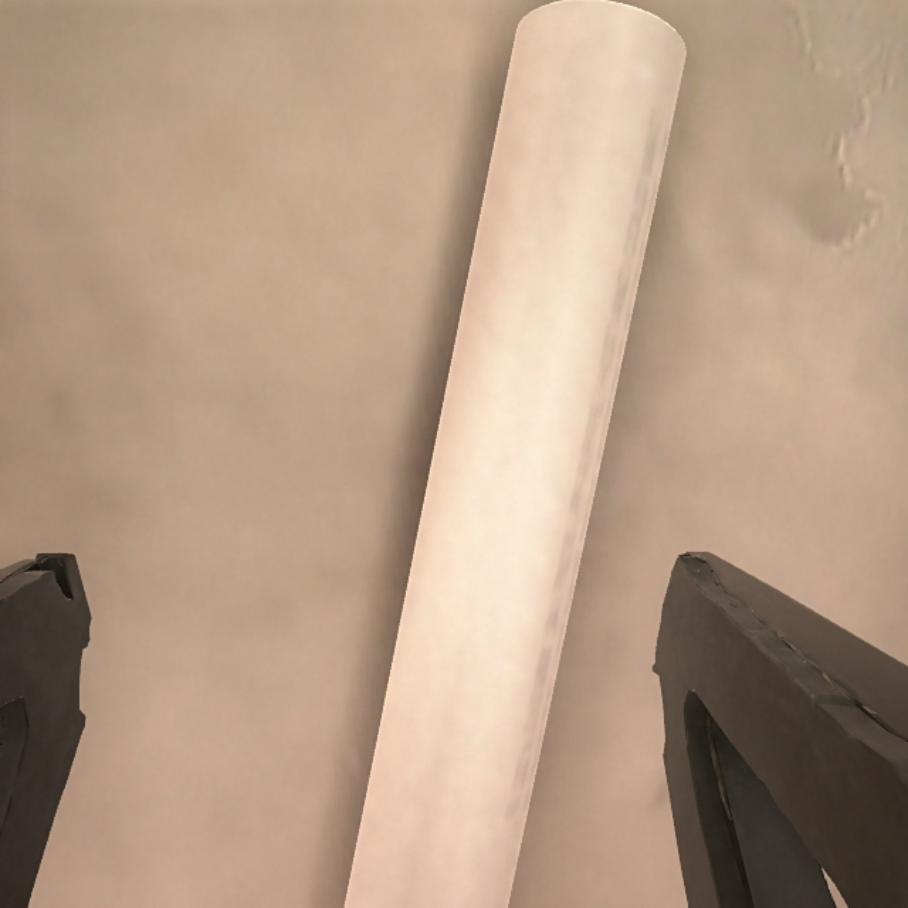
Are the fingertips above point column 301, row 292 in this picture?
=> no
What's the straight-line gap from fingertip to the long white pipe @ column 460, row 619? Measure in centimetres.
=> 5.7 centimetres
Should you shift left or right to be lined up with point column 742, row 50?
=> right
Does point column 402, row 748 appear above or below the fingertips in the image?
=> below
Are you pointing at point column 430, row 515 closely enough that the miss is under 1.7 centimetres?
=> no
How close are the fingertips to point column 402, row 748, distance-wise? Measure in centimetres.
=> 7.0 centimetres
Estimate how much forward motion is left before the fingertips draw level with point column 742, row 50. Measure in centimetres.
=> 12.6 centimetres
